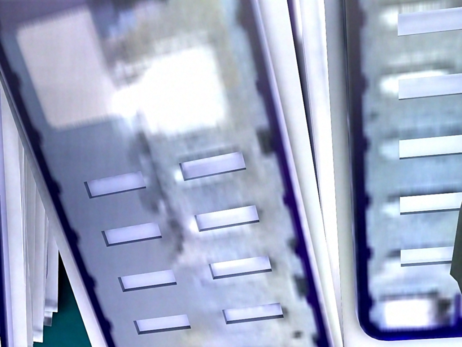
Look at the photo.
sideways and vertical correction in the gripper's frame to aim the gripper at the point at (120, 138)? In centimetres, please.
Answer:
2.4 cm left, then 1.2 cm down
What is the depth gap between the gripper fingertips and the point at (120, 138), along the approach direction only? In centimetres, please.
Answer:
Around 7.3 cm
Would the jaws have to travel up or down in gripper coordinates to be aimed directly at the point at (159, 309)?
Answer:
Down
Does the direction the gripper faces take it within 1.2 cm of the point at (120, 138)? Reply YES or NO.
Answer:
NO
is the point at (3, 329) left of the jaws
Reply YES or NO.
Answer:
YES
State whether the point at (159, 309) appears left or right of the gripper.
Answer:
Left
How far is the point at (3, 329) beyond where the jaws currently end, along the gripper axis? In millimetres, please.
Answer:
Around 96 mm
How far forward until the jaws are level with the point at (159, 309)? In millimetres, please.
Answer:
Around 71 mm
